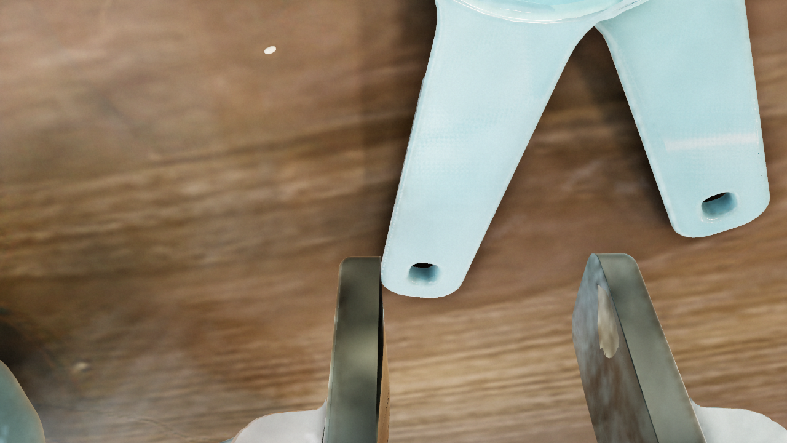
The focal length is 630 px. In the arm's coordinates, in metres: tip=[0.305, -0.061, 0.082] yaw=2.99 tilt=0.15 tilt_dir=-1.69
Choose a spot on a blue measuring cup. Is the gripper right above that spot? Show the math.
Blue measuring cup: pixel (512, 66)
Spot straight below the gripper: (463, 197)
Gap right in the picture ≈ 0.006 m
Gap up in the picture ≈ 0.032 m
Picture right, in the arm's axes = (cos(yaw), sin(yaw)) = (cos(2.99), sin(2.99)) = (-0.989, 0.151)
Picture up, in the arm's axes = (-sin(yaw), cos(yaw)) = (-0.151, -0.989)
Move = gap right × picture right + gap up × picture up = 0.006 × (-0.989, 0.151) + 0.032 × (-0.151, -0.989) = (-0.011, -0.031) m
New position = tip + move = (0.305, -0.061) + (-0.011, -0.031) = (0.294, -0.092) m
Distance to move = √((-0.011)² + (-0.031)²) = 0.033 m
Lined up (within 0.02 m)? 0.033 ≥ 0.02, so no
